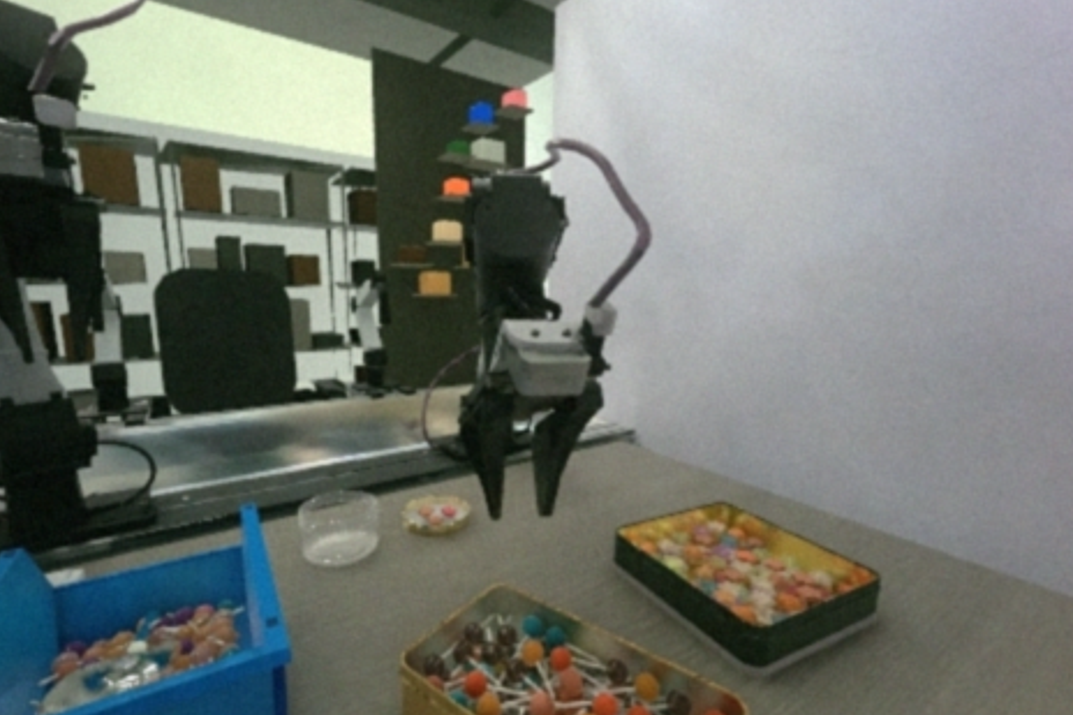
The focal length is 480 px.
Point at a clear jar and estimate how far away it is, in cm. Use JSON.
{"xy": [334, 517], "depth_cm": 57.5}
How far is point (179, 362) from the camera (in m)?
1.756
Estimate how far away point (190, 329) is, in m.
1.775
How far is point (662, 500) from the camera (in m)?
0.675
